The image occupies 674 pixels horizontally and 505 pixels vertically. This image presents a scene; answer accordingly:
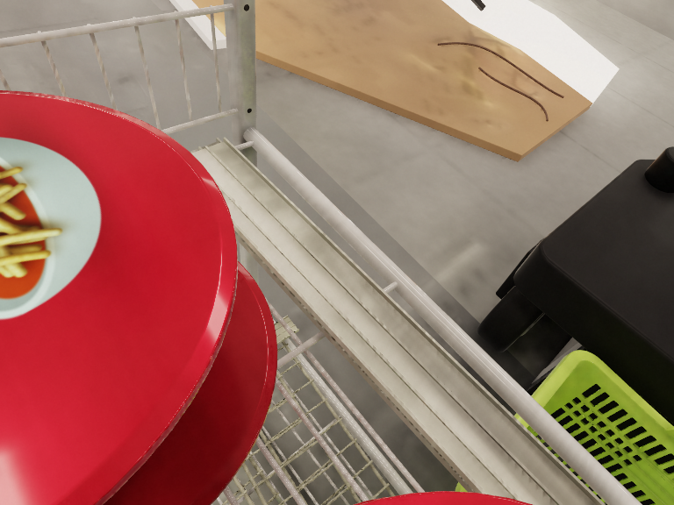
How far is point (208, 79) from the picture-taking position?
3.390 feet

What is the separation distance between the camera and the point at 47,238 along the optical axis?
0.10 meters

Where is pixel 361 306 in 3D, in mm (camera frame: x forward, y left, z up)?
(248, -14, -32)

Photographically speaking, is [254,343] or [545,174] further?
[545,174]

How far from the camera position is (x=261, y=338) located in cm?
16.4

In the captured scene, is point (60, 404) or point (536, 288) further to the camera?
point (536, 288)

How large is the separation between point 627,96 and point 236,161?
4.913 feet

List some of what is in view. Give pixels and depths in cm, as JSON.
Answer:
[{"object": "snack rack", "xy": [245, 123], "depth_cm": 33.5}, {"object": "green basket", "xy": [578, 364], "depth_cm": 48.6}]

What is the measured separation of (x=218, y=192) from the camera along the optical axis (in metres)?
0.12

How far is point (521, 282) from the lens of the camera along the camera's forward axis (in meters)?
0.55

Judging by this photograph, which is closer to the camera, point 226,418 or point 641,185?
point 226,418

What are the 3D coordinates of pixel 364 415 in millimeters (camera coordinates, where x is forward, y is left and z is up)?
(592, -39, -227)

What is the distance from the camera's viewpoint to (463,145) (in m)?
1.03

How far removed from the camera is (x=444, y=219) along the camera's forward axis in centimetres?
85.6

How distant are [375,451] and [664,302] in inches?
15.03

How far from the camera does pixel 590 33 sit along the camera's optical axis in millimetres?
1614

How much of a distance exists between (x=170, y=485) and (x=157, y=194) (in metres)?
0.09

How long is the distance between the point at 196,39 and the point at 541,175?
94.4 cm
